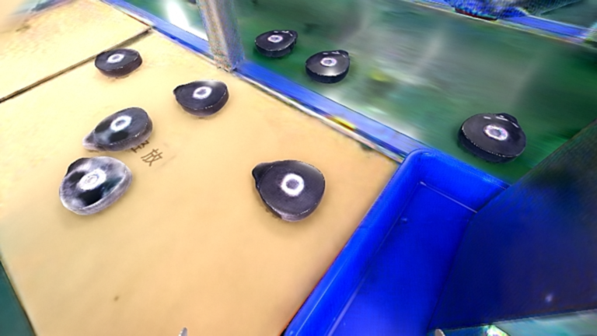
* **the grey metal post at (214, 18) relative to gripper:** 4.8 inches left, 5.7 inches up and 13.3 inches forward
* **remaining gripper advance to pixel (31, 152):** 10.0 inches
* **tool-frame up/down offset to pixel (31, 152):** 0.9 inches down
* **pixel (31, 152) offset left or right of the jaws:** 14.3 inches left
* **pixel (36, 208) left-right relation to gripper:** left
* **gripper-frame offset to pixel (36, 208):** 11.9 inches left, 2.6 inches down and 7.1 inches forward
